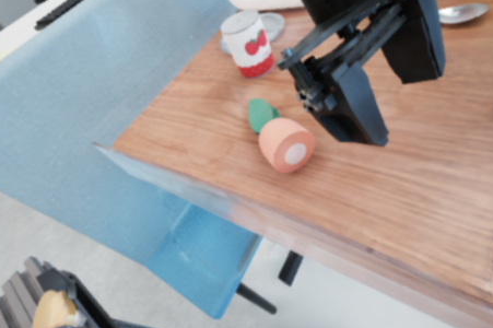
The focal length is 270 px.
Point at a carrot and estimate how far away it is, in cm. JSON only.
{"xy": [292, 137], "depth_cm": 19.8}
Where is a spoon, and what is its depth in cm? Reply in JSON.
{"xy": [462, 11], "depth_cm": 26.5}
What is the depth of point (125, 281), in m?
1.019
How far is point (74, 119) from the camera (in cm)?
41.1
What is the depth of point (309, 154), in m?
0.217
